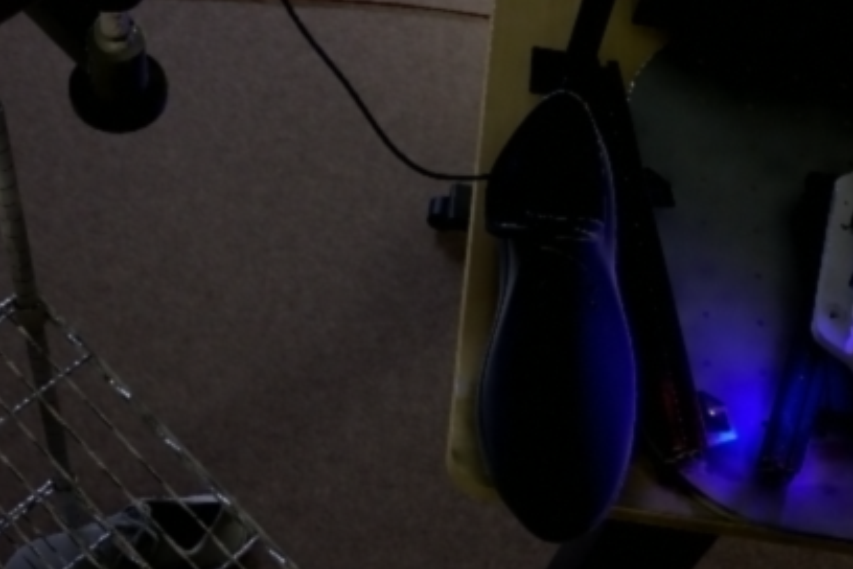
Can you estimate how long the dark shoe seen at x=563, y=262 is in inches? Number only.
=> 12.2
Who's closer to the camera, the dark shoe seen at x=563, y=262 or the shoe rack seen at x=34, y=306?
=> dark shoe
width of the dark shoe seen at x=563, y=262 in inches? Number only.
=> 3.4
